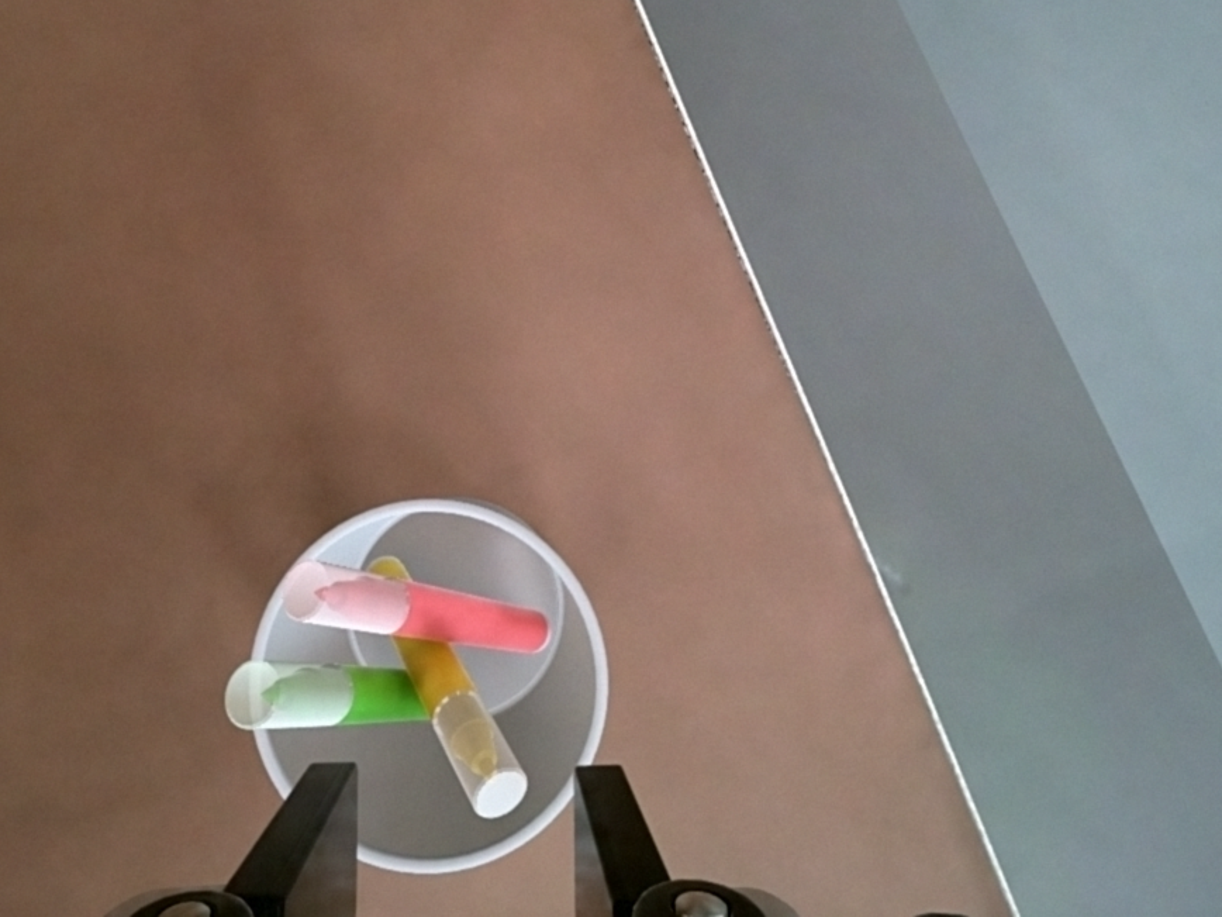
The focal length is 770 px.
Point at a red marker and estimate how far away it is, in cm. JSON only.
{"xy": [492, 623], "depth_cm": 23.8}
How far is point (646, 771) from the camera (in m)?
0.28
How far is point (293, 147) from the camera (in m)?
0.31
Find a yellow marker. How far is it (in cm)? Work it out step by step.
Pixel: (449, 709)
Edges: (435, 730), (485, 705)
Apparent size = √((485 - 435)² + (730 - 705)²) = 56 px
Actual size ≈ 1.5 cm
Depth = focal length · actual size / apparent size = 770 · 1.5 / 56 = 20.6 cm
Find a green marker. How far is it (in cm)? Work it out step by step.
Pixel: (365, 689)
Edges: (325, 663), (327, 725)
Apparent size = √((327 - 325)² + (725 - 663)²) = 62 px
Actual size ≈ 1.5 cm
Depth = focal length · actual size / apparent size = 770 · 1.5 / 62 = 18.6 cm
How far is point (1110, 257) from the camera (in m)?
1.05
